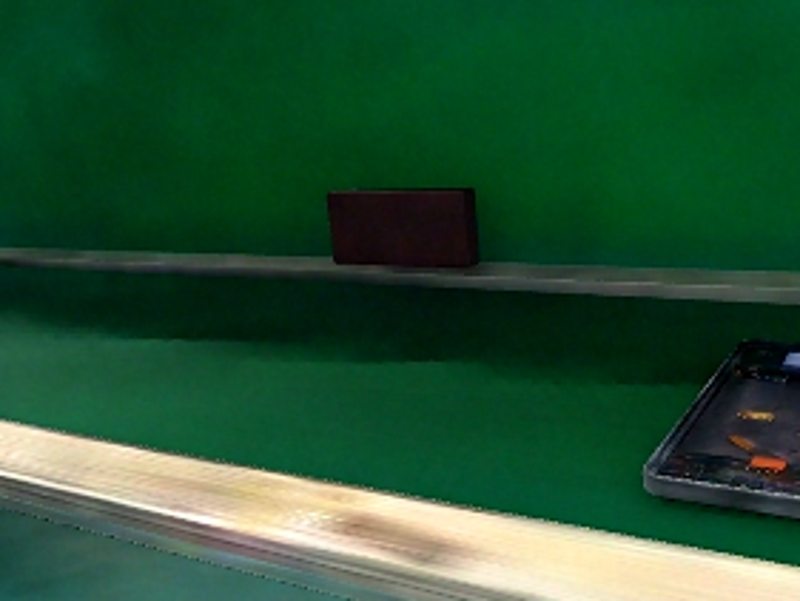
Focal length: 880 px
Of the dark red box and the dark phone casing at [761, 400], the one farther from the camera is the dark red box.
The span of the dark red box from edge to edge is 6.3 cm.
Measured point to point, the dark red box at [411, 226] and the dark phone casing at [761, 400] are 38.1 cm apart.
